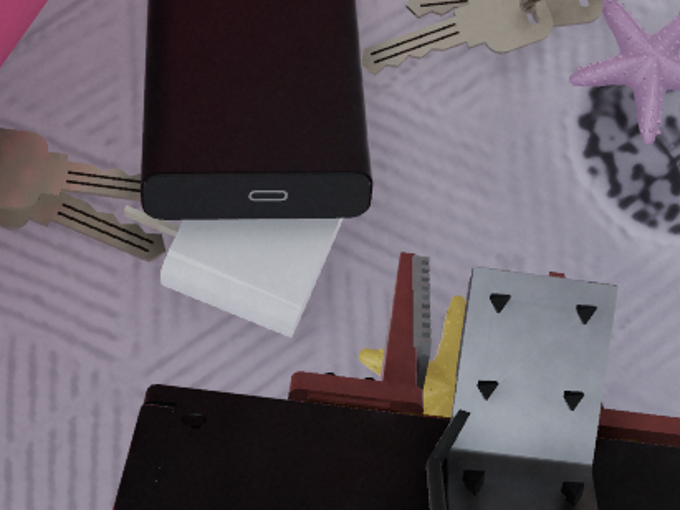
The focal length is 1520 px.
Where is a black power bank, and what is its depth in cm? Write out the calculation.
Position in the image: (260, 83)
Edges: (144, 90), (363, 90)
Apparent span = 363 - 144 = 219 px
Real span ≈ 5.5 cm
Depth = focal length * real span / apparent span = 1520 * 5.5 / 219 = 38.2 cm
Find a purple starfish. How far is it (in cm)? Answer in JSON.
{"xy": [641, 70], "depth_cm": 43.8}
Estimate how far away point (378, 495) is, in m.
0.266
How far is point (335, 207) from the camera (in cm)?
38.1
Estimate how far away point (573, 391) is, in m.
0.279
